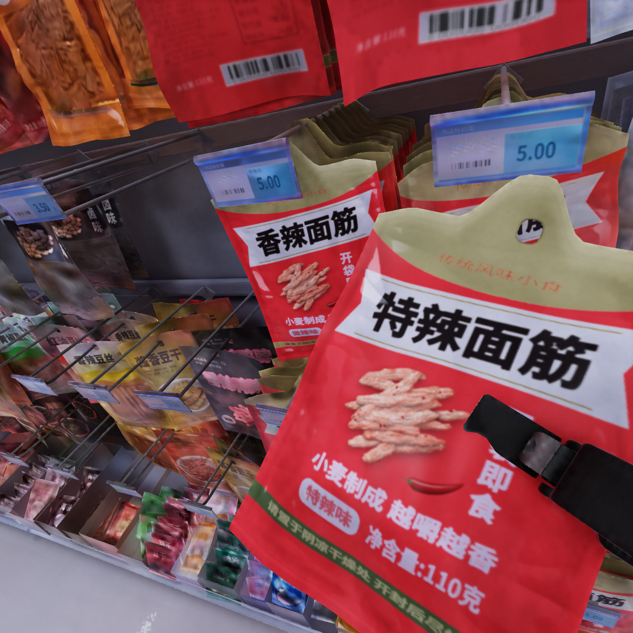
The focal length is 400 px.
(1) depth from camera for the spot at (x=464, y=305)
(Unit: cm)
Solution: 22.8 centimeters
(2) I need to know which of the spot at (x=60, y=125) and the spot at (x=539, y=276) is farther from the camera.
Solution: The spot at (x=60, y=125)
(3) Where along the depth axis is the spot at (x=240, y=561), counting from the camera, in cm?
Solution: 104.3 centimeters
(4) What's the depth to the spot at (x=236, y=477), in cm?
Solution: 95.7 centimeters
